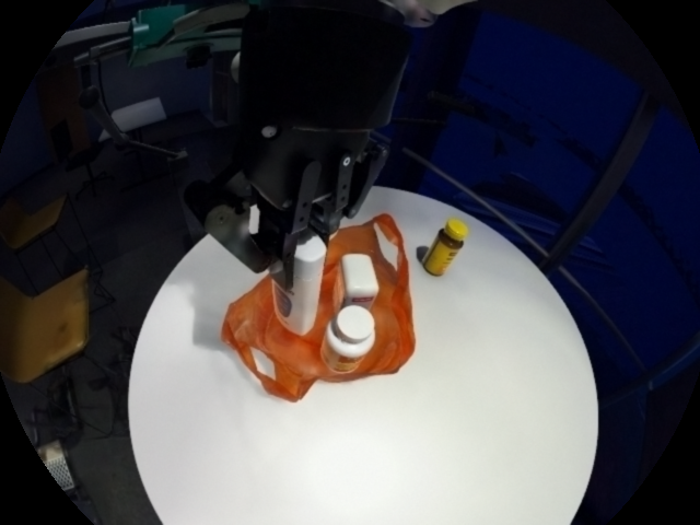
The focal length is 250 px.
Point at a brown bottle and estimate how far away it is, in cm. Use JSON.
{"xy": [441, 249], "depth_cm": 41.2}
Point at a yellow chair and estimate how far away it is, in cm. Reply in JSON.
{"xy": [71, 322], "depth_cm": 47.3}
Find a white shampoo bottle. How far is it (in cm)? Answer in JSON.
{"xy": [299, 299], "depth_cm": 19.8}
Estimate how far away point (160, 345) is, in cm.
26.7
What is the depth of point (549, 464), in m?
0.23
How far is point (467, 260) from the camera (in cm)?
51.0
